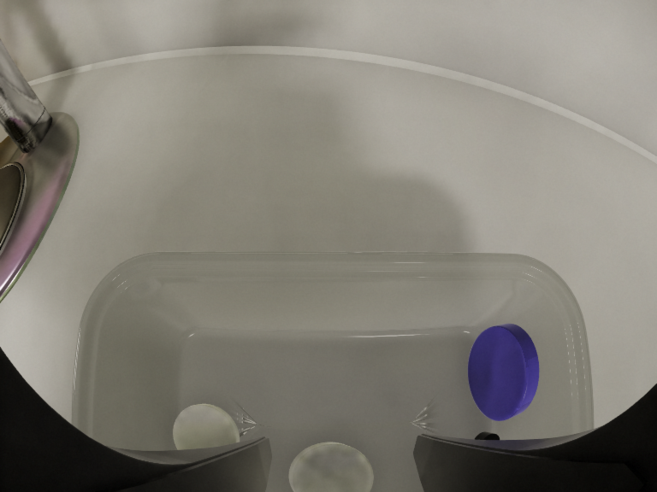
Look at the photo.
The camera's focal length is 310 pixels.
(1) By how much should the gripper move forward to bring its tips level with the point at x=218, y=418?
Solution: 0.5 inches.
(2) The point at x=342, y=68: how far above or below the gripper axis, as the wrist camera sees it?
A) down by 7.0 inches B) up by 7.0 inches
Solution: B
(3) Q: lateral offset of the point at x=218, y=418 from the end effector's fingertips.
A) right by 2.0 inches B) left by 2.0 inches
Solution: B
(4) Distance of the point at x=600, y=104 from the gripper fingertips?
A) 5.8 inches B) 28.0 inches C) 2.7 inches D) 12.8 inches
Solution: D
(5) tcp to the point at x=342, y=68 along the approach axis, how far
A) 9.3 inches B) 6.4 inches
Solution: B
